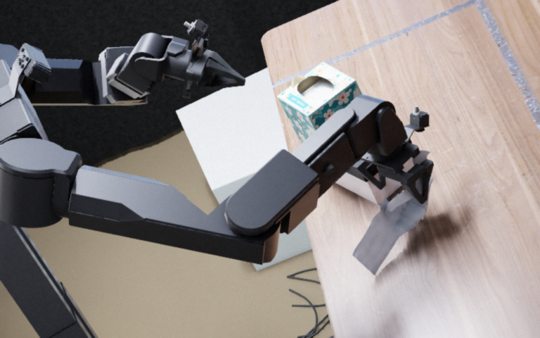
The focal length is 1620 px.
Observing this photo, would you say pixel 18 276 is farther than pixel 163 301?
No

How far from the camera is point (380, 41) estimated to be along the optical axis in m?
3.364

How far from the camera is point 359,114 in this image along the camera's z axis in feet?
8.946

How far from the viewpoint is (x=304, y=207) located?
2639 mm

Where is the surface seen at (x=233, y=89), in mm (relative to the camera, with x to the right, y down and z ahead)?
(-101, -220, 4519)

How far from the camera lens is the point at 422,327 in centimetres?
267.6

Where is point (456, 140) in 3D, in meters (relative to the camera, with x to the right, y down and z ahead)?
(0.347, -0.053, 3.015)

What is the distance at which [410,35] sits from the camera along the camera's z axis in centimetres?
333.7

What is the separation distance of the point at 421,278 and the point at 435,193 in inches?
8.48

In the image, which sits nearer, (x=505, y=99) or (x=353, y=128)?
(x=353, y=128)

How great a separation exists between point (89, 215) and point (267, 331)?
1.643 meters

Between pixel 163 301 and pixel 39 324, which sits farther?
pixel 163 301

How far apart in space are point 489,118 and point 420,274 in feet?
1.310

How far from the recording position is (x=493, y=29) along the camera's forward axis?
10.619ft

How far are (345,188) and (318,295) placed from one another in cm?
120.3

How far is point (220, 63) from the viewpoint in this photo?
2945 millimetres

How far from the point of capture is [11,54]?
2.980 metres

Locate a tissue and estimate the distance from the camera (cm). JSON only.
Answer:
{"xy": [368, 251], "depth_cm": 281.0}
